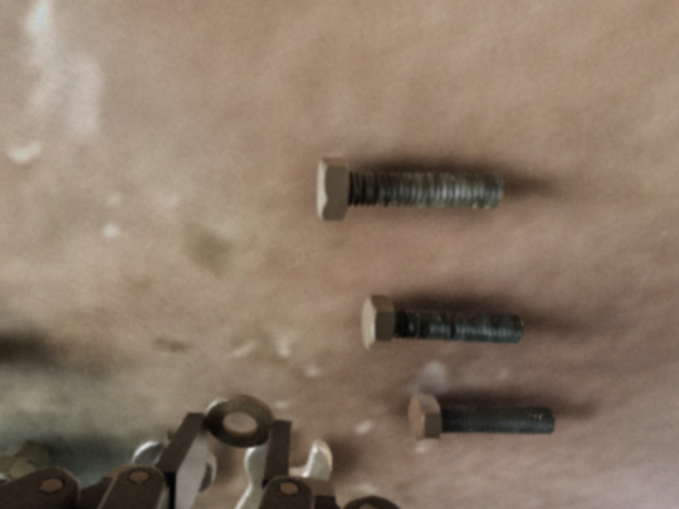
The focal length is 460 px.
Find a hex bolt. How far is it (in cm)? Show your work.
Pixel: (376, 309)
Opposite edges: (362, 322), (522, 322)
Size in pixels = 522 − 362 = 160 px
Actual size ≈ 4.8 cm
Distance = focal length × actual size / size in pixels = 460 × 4.8 / 160 = 13.8 cm
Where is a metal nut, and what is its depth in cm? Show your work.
Pixel: (40, 453)
Opposite edges: (11, 445), (49, 460)
Size in pixels = √((49 − 11)² + (460 − 445)²) = 41 px
Actual size ≈ 1.6 cm
Distance = focal length × actual size / size in pixels = 460 × 1.6 / 41 = 18.0 cm
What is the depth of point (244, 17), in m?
0.11
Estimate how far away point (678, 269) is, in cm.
13.1
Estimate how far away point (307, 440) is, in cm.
17.5
